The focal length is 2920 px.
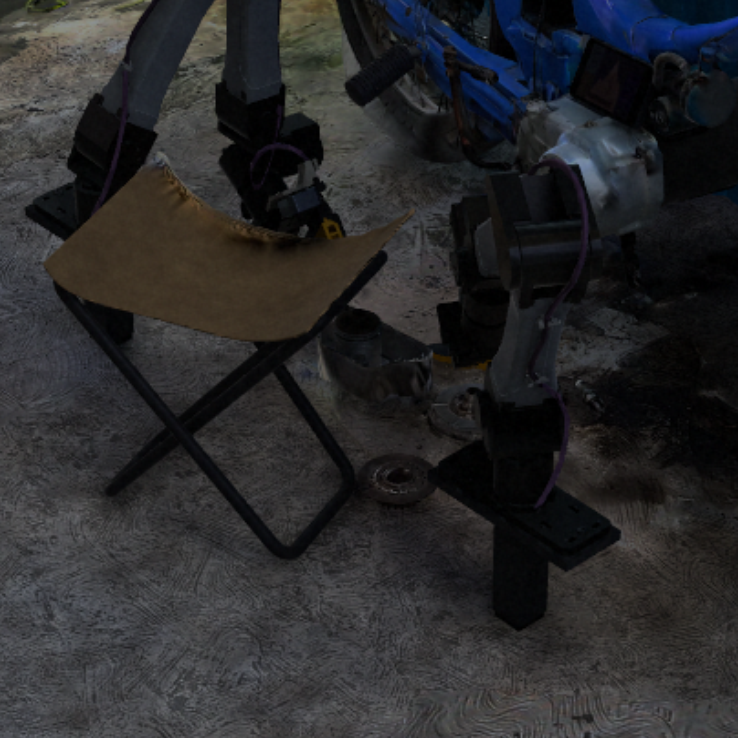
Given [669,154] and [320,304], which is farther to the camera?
[669,154]

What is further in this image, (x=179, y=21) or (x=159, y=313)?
(x=179, y=21)

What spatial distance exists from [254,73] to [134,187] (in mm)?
321

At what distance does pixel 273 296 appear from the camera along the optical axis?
3.216m

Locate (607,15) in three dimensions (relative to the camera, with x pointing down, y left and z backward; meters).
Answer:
(-0.401, -0.270, -3.316)

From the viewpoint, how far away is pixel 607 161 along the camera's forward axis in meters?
3.254

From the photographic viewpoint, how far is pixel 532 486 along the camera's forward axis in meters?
3.032

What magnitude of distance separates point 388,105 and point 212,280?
0.739 m

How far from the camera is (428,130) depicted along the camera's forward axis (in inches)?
150.55

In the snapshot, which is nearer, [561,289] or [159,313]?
[561,289]

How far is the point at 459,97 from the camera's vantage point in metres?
3.387

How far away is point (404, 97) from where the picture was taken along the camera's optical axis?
153.32 inches

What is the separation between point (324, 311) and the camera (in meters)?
3.057

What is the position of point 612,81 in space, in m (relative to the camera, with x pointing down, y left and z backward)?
(-0.325, -0.276, -3.303)

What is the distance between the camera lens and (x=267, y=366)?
122.47 inches

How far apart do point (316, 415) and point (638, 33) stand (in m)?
0.565

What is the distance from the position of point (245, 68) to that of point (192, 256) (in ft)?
1.150
